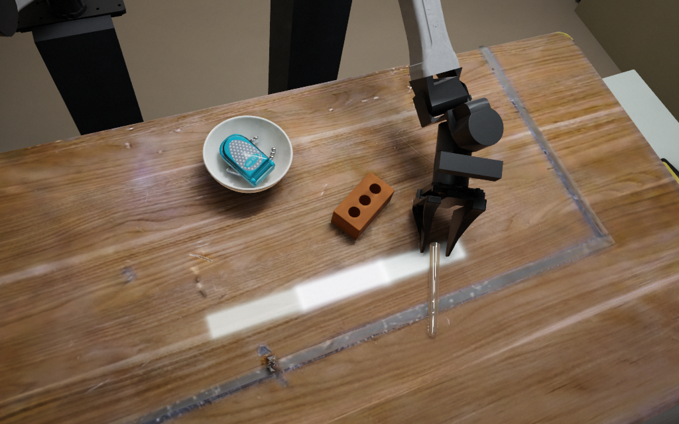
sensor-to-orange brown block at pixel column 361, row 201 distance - 88.7 centimeters.
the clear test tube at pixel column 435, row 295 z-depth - 82.9 centimeters.
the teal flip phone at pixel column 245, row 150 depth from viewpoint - 84.0 centimeters.
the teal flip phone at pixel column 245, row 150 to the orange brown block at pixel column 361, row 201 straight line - 20.5 centimeters.
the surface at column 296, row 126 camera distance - 95.7 centimeters.
